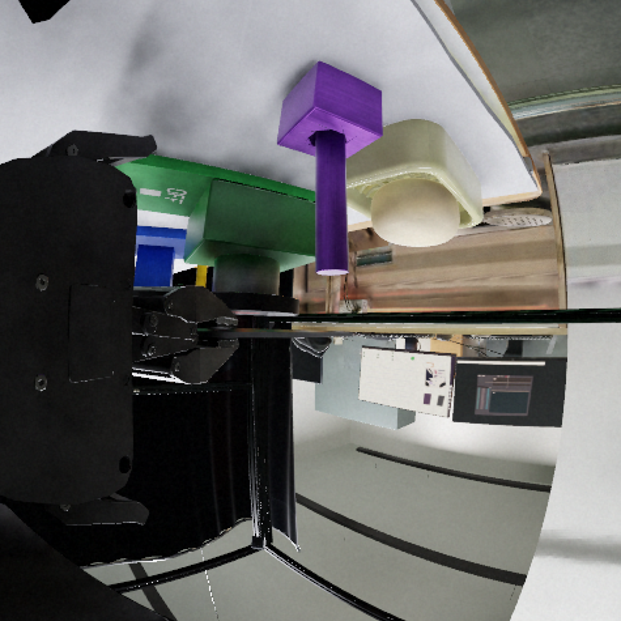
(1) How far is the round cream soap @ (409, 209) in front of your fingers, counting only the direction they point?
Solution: ~0.048 m
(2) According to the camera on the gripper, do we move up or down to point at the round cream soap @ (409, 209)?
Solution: up
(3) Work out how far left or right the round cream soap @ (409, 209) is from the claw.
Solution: right: 0.105 m
